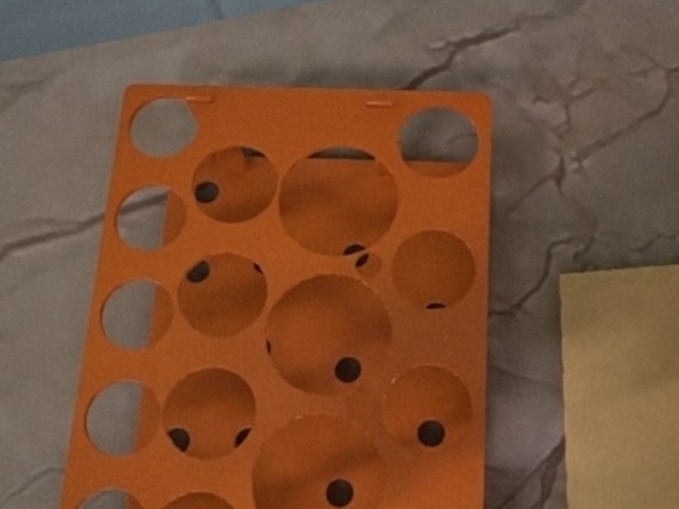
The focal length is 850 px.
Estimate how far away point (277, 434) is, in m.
0.244
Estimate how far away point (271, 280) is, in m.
0.213
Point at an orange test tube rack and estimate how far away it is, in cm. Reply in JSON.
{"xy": [290, 454], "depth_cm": 24.2}
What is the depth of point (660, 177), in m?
0.277
